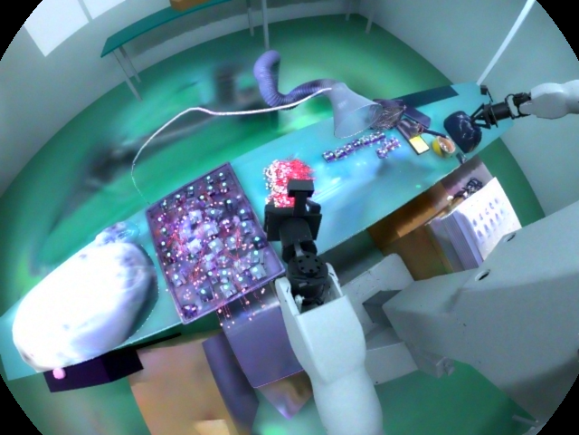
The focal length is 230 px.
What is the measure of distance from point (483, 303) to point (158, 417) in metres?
1.195

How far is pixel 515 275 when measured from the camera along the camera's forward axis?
186mm

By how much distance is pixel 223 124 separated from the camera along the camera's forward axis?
5.413 ft

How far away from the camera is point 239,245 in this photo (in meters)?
0.591

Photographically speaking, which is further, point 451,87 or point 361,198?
point 451,87

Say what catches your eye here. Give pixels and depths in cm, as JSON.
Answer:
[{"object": "white bag", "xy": [93, 296], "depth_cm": 44.6}]

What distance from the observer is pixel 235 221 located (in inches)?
24.44

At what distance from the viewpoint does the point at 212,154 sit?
1556 millimetres

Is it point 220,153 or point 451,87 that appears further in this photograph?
point 220,153

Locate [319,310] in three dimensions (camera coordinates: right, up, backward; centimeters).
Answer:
(4.2, -13.0, -29.7)

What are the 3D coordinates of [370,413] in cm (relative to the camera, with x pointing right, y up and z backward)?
(12.6, -30.5, -24.4)

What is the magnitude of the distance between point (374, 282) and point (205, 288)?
0.823 metres

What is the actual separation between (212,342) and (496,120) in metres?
1.369

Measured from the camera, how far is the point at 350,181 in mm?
671

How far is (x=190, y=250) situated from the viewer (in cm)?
57.2

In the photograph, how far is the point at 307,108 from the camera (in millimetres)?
1703

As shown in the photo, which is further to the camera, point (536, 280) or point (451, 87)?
point (451, 87)

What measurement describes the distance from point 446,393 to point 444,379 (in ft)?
0.456
